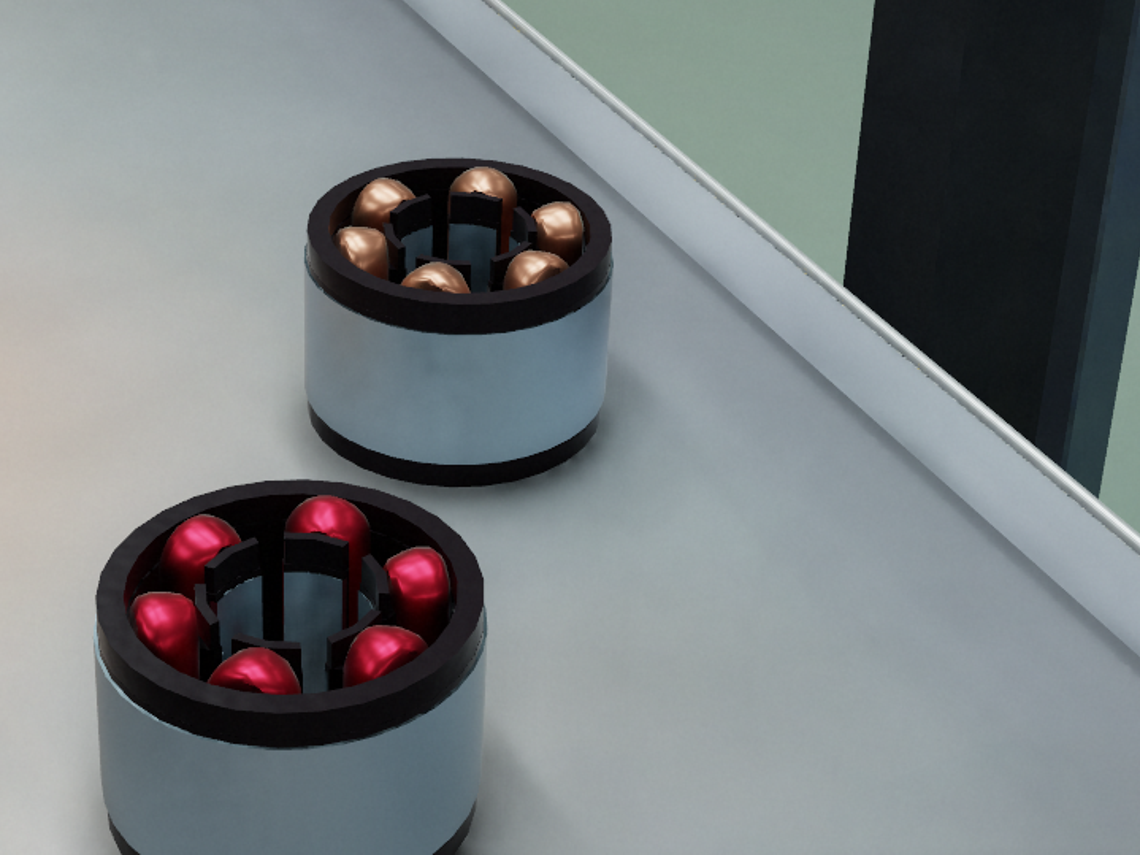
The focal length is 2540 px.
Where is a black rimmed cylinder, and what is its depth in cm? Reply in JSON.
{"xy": [225, 733], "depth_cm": 21.6}
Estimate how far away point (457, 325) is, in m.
0.277
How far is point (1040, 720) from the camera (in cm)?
25.7
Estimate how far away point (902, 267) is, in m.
0.903
